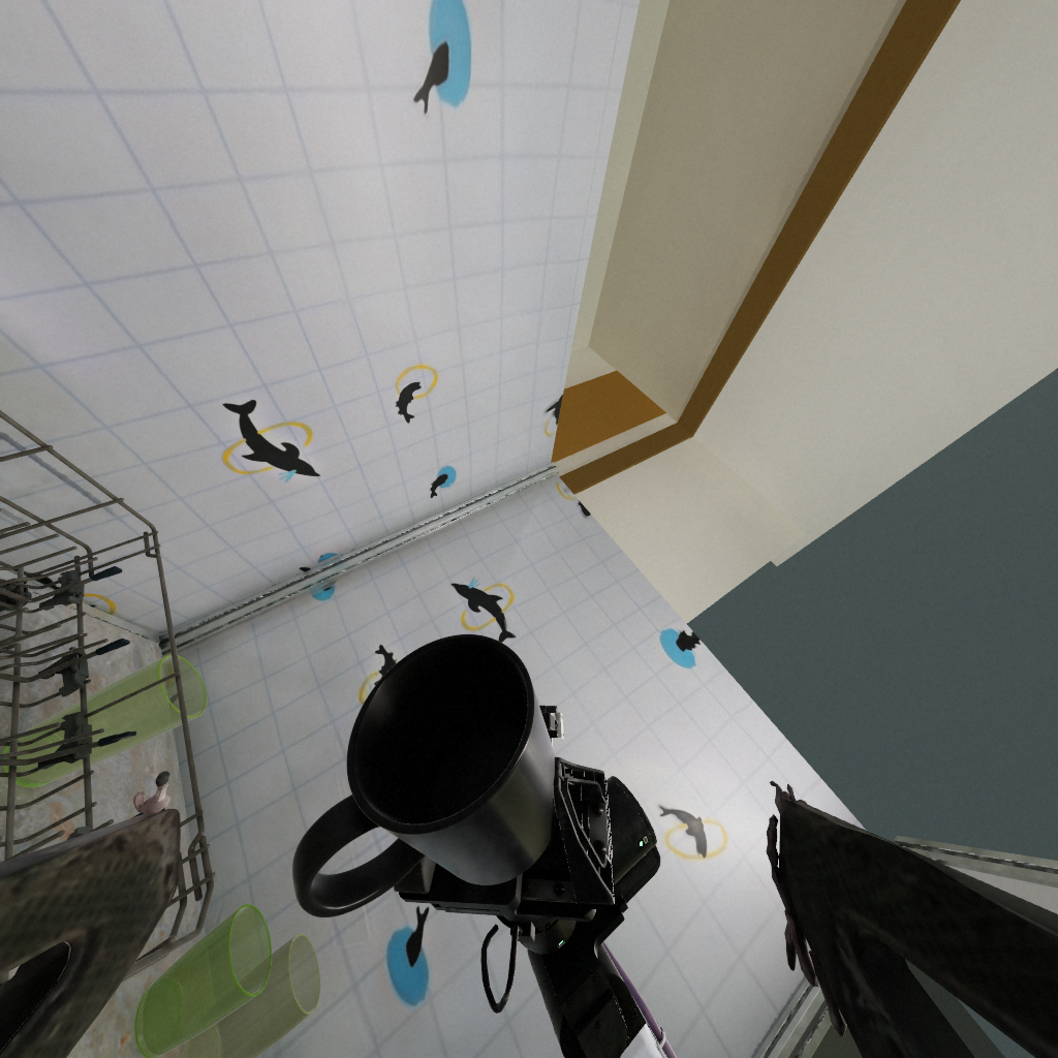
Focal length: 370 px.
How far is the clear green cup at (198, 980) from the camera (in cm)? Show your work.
Actual size ≈ 7.9 cm
Edge pixels: (179, 956), (227, 1015)
Size in the image = √((227 − 179)² + (1015 − 956)²) = 76 px
Depth = focal length × actual size / size in the image = 370 × 7.9 / 76 = 38.5 cm
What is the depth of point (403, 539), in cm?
88.9
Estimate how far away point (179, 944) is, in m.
0.27
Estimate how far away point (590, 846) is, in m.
0.20
